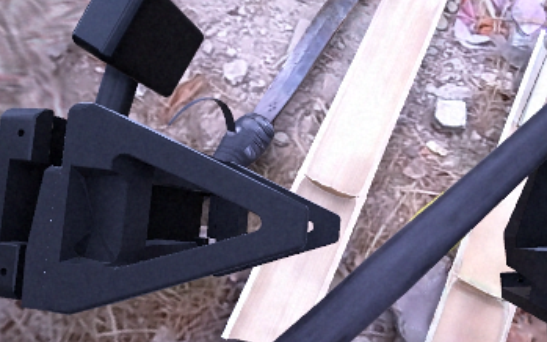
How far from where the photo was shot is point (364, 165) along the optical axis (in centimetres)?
33.4

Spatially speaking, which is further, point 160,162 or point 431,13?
point 431,13

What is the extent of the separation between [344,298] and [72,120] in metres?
0.106

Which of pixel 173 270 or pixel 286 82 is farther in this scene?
pixel 286 82

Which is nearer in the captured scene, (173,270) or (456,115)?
(173,270)

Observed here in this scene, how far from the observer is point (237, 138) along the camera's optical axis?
1.111 feet

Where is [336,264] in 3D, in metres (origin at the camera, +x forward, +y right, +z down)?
(0.282, 0.064, 0.092)

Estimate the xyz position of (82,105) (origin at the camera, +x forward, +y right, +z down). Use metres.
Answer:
(0.117, -0.055, -0.018)

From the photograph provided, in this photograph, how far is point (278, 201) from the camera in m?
0.105

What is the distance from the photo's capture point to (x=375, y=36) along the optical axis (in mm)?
386

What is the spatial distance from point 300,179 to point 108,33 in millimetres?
195

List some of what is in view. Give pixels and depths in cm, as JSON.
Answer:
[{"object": "hammer", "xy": [394, 270], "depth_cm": 10.2}, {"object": "machete", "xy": [257, 126], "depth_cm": 34.4}]

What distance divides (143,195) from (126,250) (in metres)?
0.020

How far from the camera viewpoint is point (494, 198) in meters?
0.096

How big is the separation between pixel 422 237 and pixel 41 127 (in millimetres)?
135

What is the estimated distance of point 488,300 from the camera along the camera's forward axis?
10.17 inches

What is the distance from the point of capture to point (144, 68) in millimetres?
180

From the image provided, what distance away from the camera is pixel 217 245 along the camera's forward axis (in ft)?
0.350
